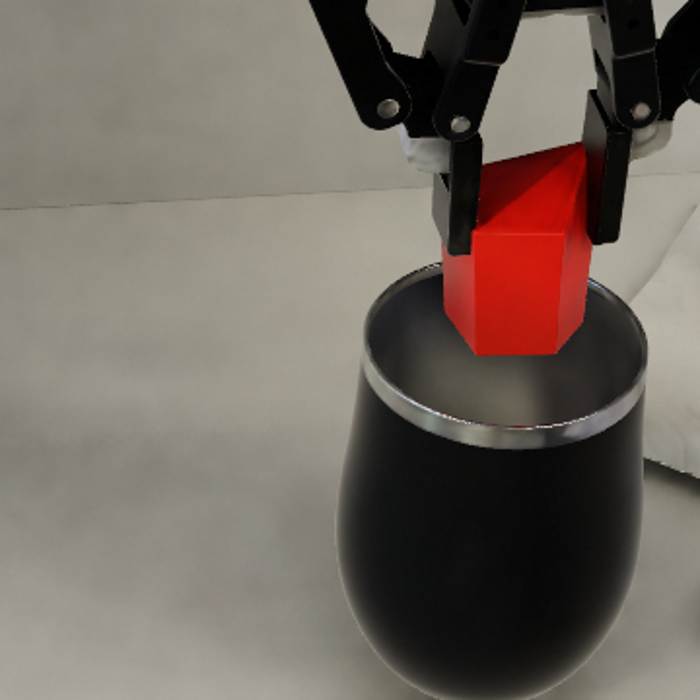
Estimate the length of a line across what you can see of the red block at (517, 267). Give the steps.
Physical span ≈ 5.3 cm
Edges: (513, 157), (521, 355)
Span in the image = √((521 - 513)² + (355 - 157)²) = 198 px
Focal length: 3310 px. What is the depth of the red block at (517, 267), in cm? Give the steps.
Distance = focal length × physical span / span in the image = 3310 × 5.3 / 198 = 88.6 cm
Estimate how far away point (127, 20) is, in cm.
110.6
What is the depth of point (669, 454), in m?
1.051
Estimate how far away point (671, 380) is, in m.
1.088
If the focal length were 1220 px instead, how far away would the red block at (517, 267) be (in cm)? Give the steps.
Distance = focal length × physical span / span in the image = 1220 × 5.3 / 198 = 32.7 cm
